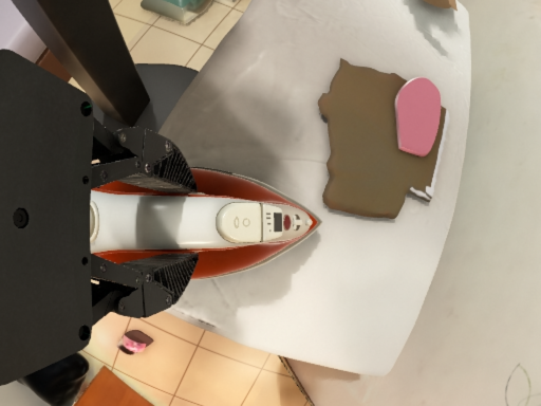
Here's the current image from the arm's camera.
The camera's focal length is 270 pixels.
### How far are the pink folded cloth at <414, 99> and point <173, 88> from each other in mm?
954mm

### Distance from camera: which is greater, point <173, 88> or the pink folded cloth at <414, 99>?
point <173, 88>

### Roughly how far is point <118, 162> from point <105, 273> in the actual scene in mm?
47mm

